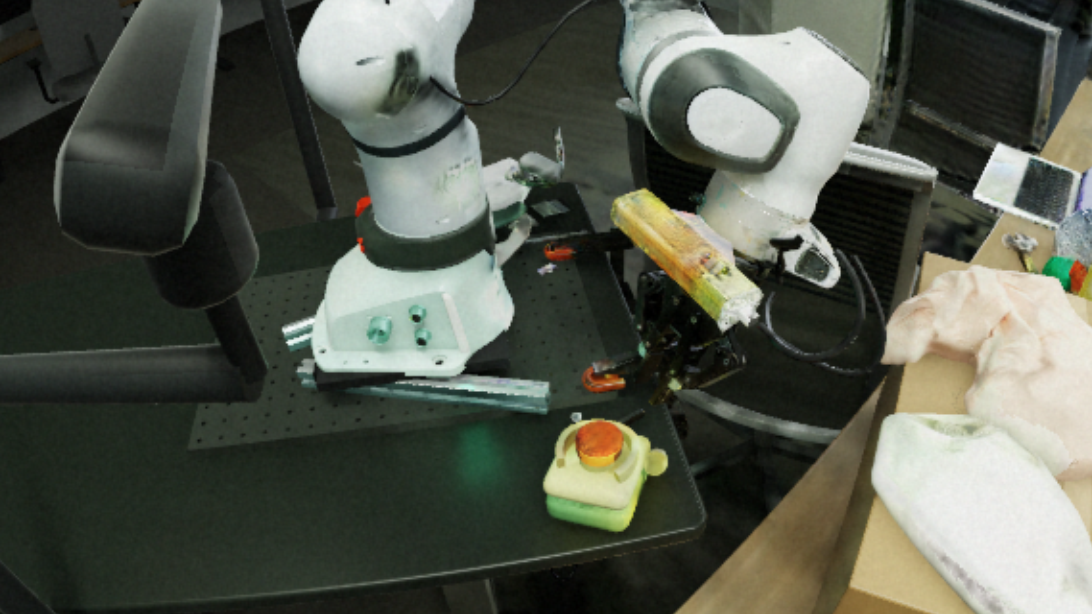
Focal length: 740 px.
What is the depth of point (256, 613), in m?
1.312
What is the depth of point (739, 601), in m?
0.745
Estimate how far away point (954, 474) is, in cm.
48.8
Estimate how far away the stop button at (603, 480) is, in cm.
64.3
